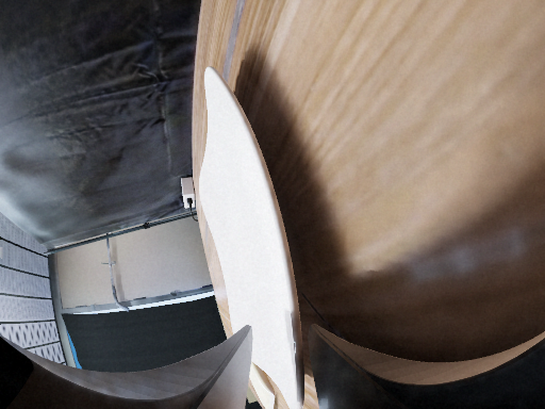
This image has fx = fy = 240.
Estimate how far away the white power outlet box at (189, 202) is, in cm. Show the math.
Real size: about 16.0 cm
Edge pixels: (186, 177), (192, 219)
Size in pixels = sqrt((192 - 186)^2 + (219 - 177)^2) = 42 px
Distance from the camera = focal length * real size / size in pixels = 240 * 16.0 / 42 = 91.4 cm
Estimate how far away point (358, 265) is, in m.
0.073
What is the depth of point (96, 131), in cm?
48.5
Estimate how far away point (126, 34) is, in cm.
30.1
